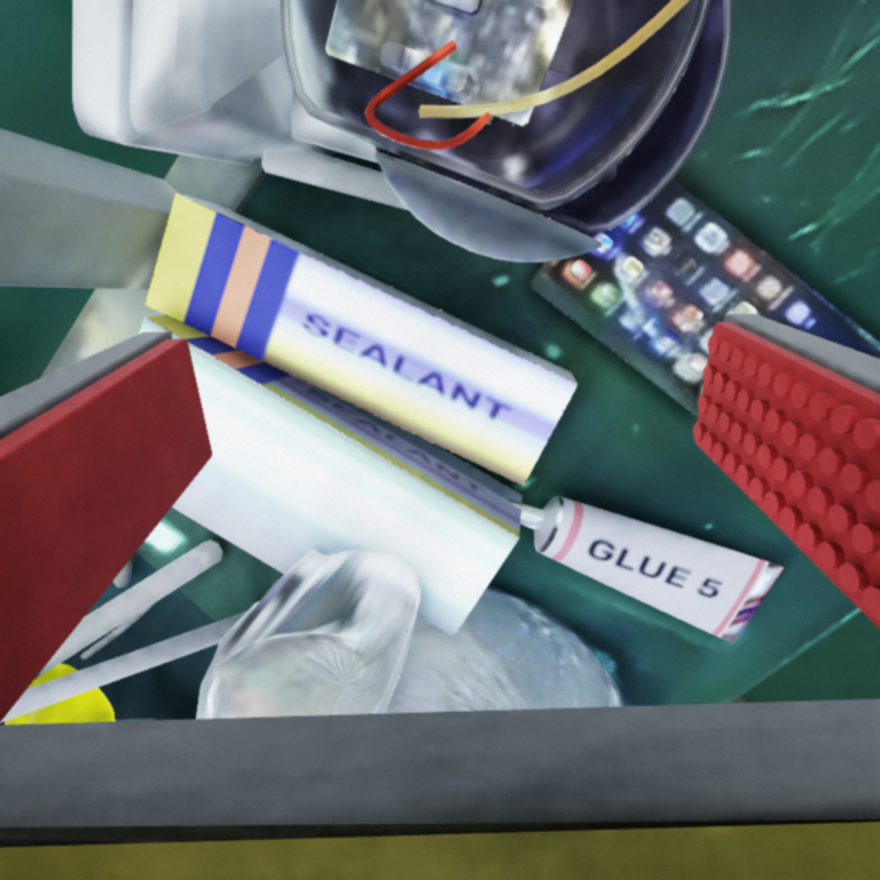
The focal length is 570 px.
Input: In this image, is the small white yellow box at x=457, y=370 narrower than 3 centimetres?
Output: Nope.
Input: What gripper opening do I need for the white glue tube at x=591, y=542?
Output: 4.3 centimetres.
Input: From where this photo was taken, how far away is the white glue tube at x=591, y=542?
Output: 30.0 centimetres.
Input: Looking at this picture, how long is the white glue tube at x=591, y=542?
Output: 13.9 centimetres.
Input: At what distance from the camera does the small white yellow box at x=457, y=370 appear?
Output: 27.8 centimetres.
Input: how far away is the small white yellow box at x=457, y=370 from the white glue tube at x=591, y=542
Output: 11.6 centimetres.
